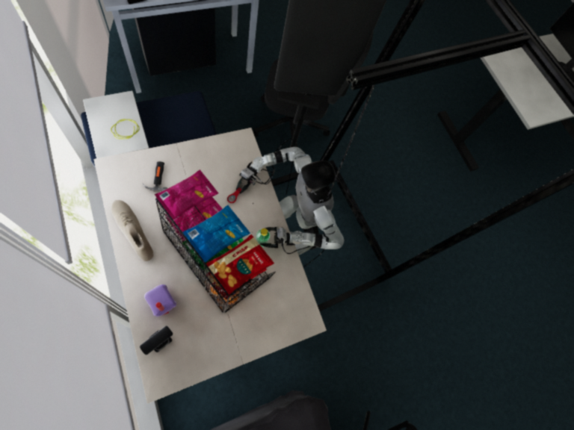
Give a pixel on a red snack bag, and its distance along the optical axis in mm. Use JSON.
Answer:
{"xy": [248, 251], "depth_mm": 1482}

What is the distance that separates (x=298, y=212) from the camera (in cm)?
208.3

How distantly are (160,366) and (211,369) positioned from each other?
216 millimetres

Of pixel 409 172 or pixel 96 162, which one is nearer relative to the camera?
pixel 96 162

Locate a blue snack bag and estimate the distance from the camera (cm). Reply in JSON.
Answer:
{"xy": [202, 240], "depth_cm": 147.4}

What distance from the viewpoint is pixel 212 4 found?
8.474ft

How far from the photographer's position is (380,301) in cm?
272.0

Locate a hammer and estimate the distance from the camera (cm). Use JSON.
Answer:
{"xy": [159, 173], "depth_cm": 194.5}

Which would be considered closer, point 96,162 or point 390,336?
point 96,162

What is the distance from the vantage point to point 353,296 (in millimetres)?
2701

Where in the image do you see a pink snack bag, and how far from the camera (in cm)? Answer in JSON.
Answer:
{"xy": [190, 198], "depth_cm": 152.4}

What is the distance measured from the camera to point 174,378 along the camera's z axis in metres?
1.631

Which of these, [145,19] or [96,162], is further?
[145,19]

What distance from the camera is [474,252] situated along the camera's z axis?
2983mm

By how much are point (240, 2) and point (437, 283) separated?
2421 mm

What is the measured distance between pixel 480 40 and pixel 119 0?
211.3cm

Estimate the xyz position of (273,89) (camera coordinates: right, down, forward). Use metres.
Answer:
(-0.096, -0.870, 2.682)

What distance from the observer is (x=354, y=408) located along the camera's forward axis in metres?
2.427

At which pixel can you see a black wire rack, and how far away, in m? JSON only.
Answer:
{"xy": [226, 305], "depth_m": 1.588}

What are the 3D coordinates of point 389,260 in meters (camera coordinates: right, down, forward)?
(0.755, 0.332, 2.850)

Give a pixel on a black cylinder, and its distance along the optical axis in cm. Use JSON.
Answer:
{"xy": [154, 342], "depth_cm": 155.3}

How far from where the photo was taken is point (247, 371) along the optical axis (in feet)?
7.923

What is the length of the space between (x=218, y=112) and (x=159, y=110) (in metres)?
0.892
